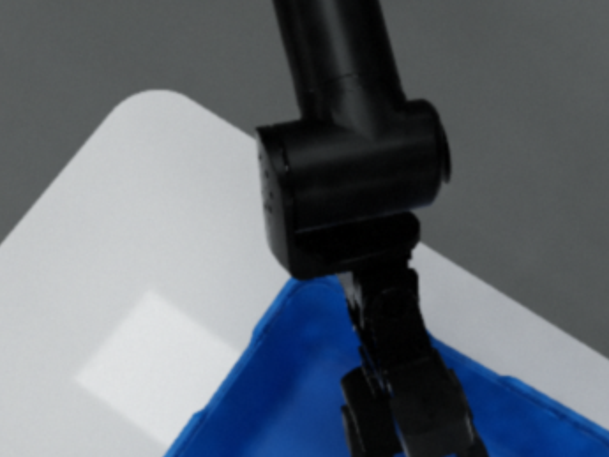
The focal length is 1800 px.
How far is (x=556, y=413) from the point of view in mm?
1439

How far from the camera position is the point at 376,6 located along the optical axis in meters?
1.275

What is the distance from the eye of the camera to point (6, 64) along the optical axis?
2561 millimetres

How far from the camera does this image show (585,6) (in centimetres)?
254.1

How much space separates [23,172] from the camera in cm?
248.5

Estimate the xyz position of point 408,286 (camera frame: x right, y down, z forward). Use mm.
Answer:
(73, 41, 1262)

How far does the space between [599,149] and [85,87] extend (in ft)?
2.354

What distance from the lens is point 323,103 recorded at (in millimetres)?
1241

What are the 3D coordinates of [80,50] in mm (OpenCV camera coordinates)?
(-315, -251, 2564)

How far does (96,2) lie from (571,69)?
0.681 m

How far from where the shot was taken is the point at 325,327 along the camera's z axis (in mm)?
1534

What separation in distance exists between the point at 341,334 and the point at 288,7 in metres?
0.361

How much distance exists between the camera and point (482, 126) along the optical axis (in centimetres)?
246.9

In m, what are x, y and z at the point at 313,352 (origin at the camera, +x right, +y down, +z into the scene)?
(0.008, 0.106, 1.546)

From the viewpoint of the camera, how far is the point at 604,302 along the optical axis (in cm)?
234.5
